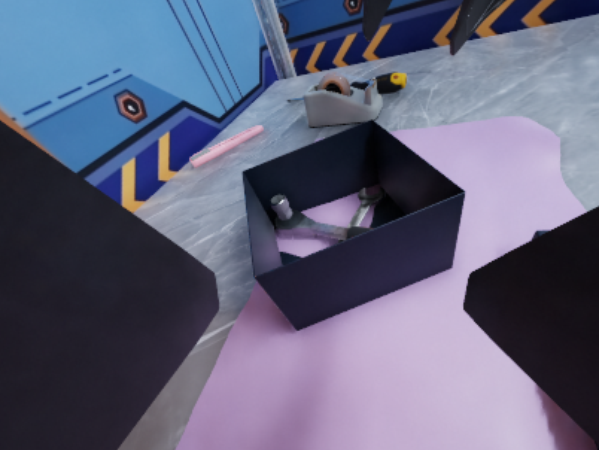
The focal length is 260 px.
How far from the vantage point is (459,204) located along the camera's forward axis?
0.452 ft

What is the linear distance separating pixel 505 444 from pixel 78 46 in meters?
0.586

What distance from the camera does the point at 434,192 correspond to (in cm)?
16.6

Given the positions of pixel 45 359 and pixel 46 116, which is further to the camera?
pixel 46 116

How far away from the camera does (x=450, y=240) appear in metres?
0.157

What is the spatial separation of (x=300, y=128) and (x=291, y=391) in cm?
40.0

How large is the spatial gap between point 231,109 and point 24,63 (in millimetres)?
338

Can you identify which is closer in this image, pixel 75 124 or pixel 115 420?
pixel 115 420

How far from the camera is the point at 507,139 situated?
0.255 metres

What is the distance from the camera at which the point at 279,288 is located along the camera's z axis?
0.150m

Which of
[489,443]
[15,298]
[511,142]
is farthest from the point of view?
[511,142]

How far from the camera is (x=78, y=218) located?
35mm

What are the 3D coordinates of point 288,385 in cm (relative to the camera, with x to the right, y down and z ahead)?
(-0.5, 10.5, 16.2)

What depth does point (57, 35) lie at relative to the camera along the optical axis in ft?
1.203

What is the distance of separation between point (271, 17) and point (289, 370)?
0.786m

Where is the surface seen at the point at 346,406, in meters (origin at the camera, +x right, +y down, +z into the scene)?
(0.029, 0.106, 0.142)

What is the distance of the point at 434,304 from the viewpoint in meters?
0.166

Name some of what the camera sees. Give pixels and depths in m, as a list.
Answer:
- pink utility knife [218, 149]: 0.468 m
- white tape dispenser [341, 100]: 0.389 m
- silver open-end wrench [377, 198]: 0.248 m
- dark blue box [349, 280]: 0.160 m
